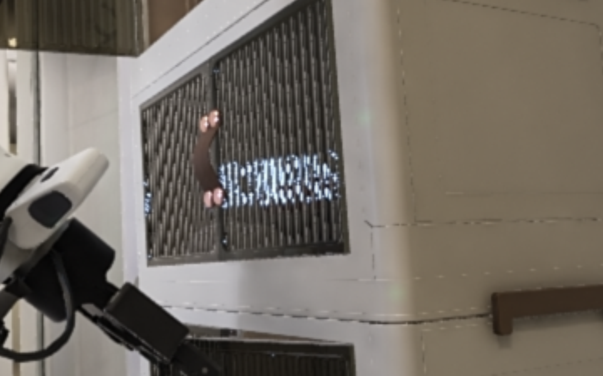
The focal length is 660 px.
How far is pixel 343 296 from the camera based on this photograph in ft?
1.598

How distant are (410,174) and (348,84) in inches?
3.09

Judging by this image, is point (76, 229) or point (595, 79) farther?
point (595, 79)

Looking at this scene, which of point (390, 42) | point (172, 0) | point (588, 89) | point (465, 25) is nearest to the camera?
point (390, 42)

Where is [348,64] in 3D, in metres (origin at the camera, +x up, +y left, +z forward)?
(0.087, -0.030, 0.485)

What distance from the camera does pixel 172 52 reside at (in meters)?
0.736

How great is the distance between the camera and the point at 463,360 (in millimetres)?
469

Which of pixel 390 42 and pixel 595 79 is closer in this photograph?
pixel 390 42

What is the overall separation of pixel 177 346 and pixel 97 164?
0.145m

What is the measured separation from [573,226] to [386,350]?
200 millimetres

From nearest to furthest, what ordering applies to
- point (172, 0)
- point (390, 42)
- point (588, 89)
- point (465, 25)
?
1. point (390, 42)
2. point (465, 25)
3. point (588, 89)
4. point (172, 0)

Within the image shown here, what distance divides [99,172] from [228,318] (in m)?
0.220

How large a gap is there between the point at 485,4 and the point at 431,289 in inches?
8.67

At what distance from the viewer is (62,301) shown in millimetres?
471

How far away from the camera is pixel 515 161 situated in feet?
1.725

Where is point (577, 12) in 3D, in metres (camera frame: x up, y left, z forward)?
(0.142, -0.218, 0.590)

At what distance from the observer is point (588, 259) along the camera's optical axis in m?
0.559

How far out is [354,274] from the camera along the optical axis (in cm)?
47.7

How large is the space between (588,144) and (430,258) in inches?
7.77

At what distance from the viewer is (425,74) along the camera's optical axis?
48.4cm

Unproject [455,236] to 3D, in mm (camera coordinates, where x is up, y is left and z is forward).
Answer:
(-34, -102, 481)

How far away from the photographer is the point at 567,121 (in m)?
0.566
